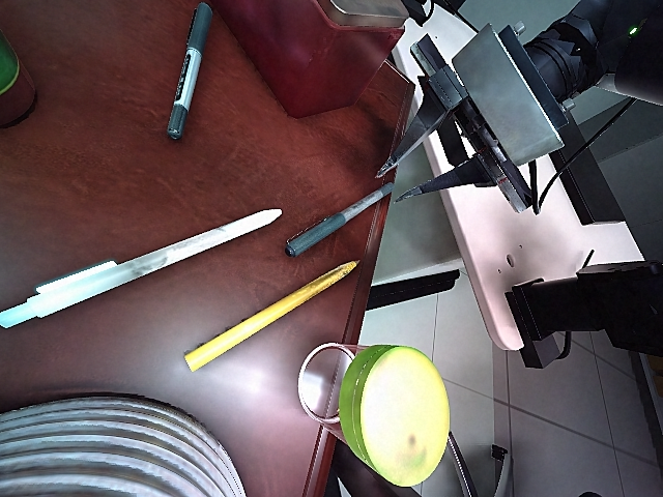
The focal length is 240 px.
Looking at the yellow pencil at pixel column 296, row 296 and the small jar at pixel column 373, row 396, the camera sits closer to the small jar.
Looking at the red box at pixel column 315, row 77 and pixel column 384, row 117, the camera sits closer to the red box at pixel column 315, row 77.
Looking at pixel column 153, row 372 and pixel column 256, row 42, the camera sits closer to pixel column 153, row 372.
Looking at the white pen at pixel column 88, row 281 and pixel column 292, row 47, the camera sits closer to the white pen at pixel column 88, row 281.
